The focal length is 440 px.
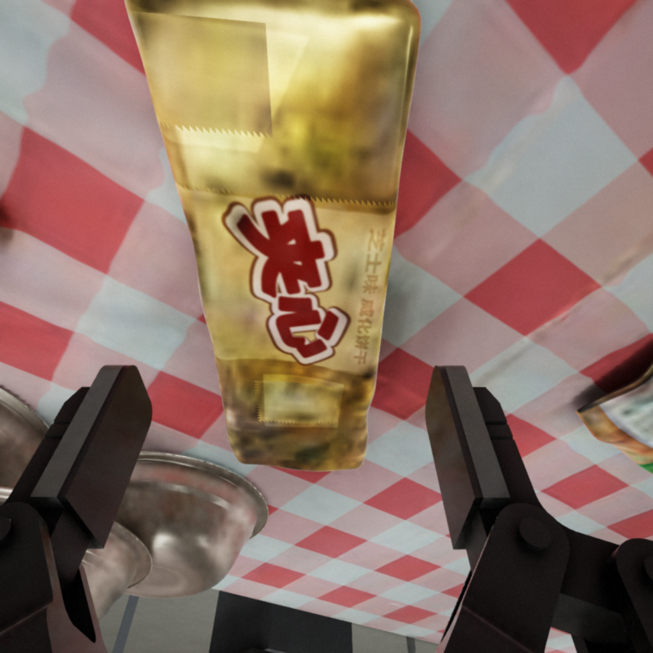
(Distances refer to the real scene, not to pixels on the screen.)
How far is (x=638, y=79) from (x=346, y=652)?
69.1cm

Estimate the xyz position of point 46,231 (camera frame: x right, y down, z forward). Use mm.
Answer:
(-105, -36, 165)

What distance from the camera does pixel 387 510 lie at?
0.303 meters

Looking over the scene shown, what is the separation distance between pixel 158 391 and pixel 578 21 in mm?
219

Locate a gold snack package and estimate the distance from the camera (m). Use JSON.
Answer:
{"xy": [238, 85], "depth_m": 0.093}

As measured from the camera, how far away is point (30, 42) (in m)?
0.126

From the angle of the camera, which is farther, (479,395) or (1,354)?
(1,354)

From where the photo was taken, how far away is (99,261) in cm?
17.3

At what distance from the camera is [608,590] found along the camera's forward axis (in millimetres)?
74

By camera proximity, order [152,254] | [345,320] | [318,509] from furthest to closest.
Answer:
[318,509]
[152,254]
[345,320]

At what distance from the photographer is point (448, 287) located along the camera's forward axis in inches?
7.14

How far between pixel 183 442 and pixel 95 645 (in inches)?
7.01

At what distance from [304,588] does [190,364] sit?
28.9 cm

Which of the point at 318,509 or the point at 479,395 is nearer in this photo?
the point at 479,395

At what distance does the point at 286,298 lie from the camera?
0.430ft

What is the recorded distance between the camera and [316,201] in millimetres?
109

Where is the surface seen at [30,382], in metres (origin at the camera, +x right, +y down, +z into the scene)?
(-0.147, 0.028, 0.219)

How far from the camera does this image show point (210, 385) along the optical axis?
0.723ft
